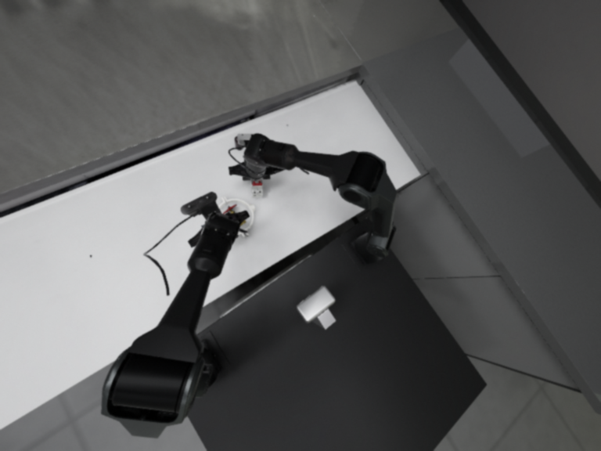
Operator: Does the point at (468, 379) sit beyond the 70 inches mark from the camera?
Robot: no
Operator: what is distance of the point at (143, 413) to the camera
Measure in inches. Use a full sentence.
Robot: The estimated depth of the point at (143, 413) from the camera is 12.2 inches.
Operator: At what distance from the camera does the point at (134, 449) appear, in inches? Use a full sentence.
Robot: The point at (134, 449) sits 46.2 inches from the camera.
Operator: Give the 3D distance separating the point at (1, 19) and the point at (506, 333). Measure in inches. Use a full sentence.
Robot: The direct distance between the point at (1, 19) and the point at (506, 333) works out to 81.1 inches.
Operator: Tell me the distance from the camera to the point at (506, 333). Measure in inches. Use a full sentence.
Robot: The z-distance from the camera to the point at (506, 333) is 39.6 inches.
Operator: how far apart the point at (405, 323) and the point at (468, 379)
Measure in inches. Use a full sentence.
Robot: Measured point to point, the point at (405, 323) and the point at (468, 379) are 11.0 inches apart.
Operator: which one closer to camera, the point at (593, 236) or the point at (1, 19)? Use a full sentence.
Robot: Checking the point at (593, 236) against the point at (1, 19), the one with less depth is the point at (1, 19).
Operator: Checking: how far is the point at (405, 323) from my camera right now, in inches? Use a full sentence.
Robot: In camera coordinates, the point at (405, 323) has a depth of 31.7 inches.
